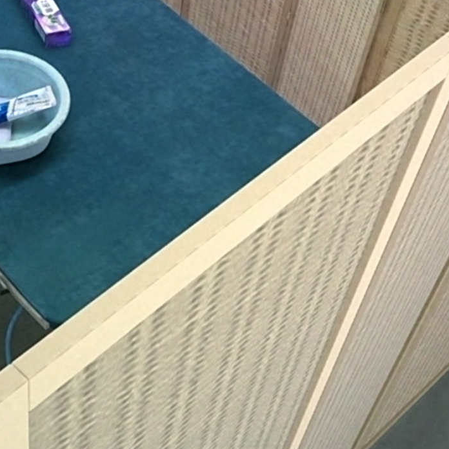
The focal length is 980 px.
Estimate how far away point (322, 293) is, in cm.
94.7
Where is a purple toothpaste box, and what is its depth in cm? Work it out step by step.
Position in the image: (31, 6)
Edges: (29, 20), (56, 4)
Apparent size = √((56 − 29)² + (20 − 4)²) = 31 px
Actual size ≈ 6.6 cm
Depth = focal length × actual size ÷ apparent size = 980 × 6.6 ÷ 31 = 208.6 cm
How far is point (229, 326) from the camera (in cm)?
77.9
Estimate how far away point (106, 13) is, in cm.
215.0
